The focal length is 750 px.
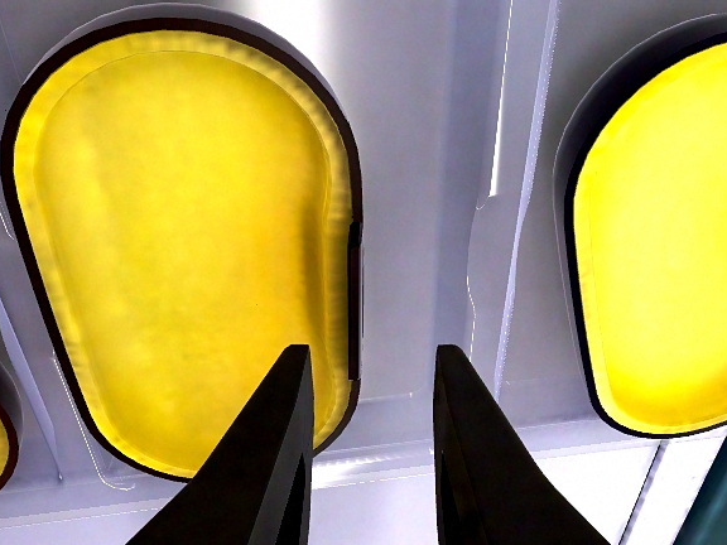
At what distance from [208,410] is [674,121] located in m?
0.092

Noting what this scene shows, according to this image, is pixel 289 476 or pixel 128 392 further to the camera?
pixel 128 392

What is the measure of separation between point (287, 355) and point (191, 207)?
27mm

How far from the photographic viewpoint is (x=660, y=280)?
133 millimetres

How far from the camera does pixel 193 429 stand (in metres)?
0.136

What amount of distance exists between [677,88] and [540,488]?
0.067 metres

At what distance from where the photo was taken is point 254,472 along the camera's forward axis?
7.4 centimetres

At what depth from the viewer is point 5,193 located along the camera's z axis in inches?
3.69

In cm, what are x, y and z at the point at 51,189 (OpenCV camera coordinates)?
(-4.1, -1.1, 9.9)

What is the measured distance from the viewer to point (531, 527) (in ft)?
0.214

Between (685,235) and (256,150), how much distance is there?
7.5 cm

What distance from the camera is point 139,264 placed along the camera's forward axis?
4.52 inches

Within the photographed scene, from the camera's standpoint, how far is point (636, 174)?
0.117m

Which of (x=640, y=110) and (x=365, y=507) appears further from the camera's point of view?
(x=365, y=507)

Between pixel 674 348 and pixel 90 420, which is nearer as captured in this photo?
pixel 90 420

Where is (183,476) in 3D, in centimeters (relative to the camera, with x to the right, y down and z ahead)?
(-3.2, 3.6, 13.3)

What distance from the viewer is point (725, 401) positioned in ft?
0.478

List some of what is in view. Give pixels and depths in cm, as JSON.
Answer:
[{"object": "case", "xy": [158, 206], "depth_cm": 10.9}]
